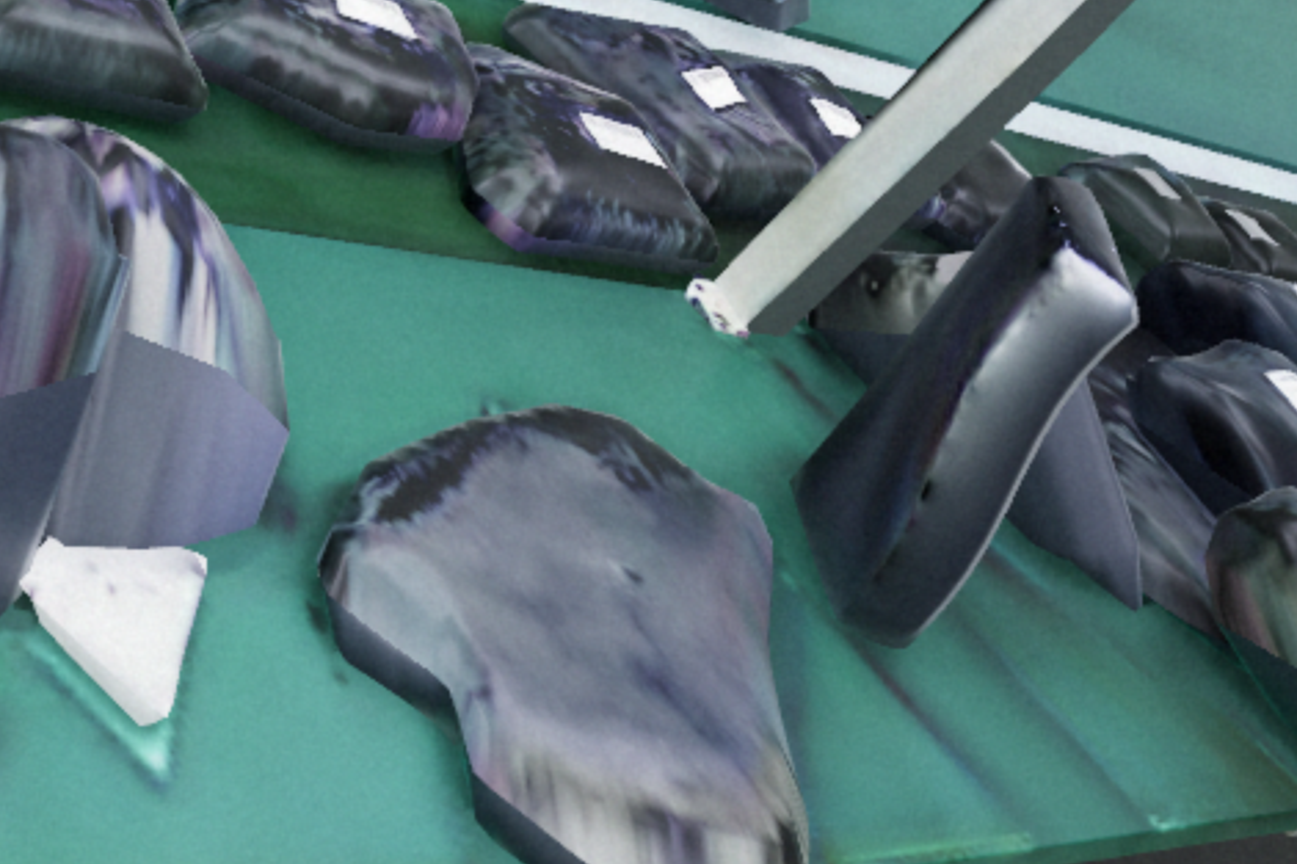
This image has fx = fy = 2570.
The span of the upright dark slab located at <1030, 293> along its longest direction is 0.25 metres.
